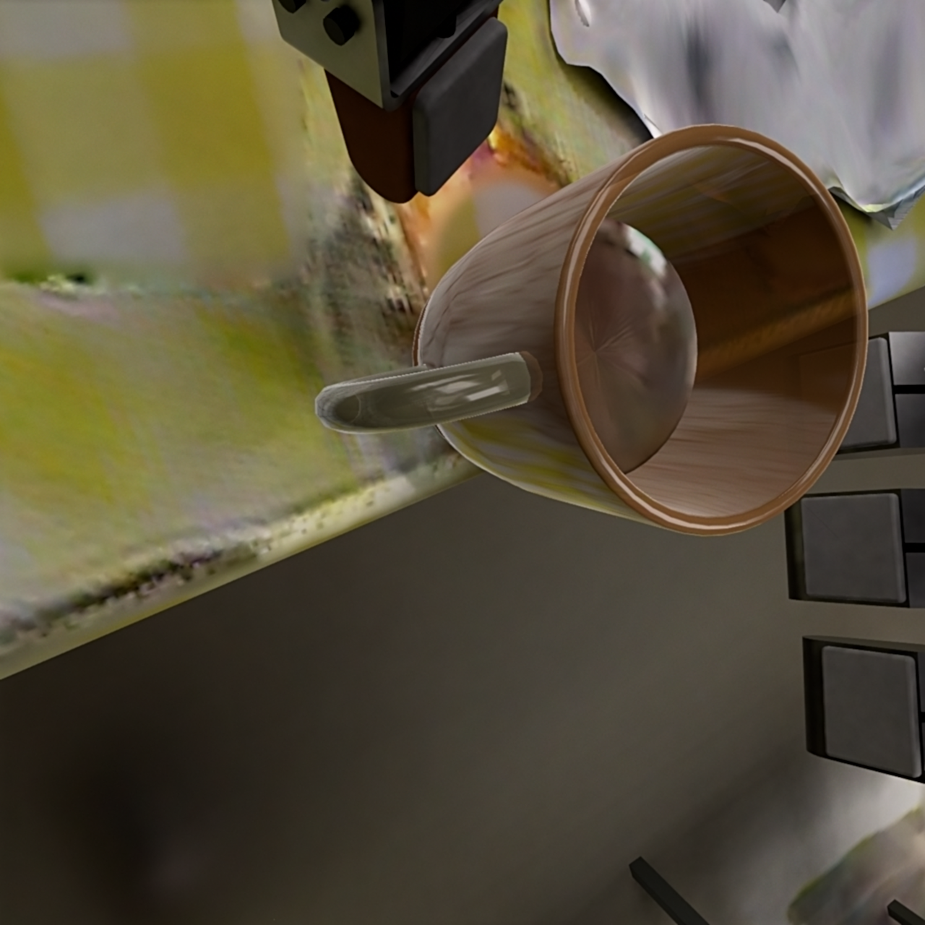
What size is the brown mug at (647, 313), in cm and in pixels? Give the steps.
Physical size ≈ 9.2 cm
Opposite edges: (463, 255), (862, 381)
Size in pixels = √((862 - 463)² + (381 - 255)²) = 418 px
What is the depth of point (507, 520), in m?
1.057
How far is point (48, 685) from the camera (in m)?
0.822
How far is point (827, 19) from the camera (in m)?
0.225
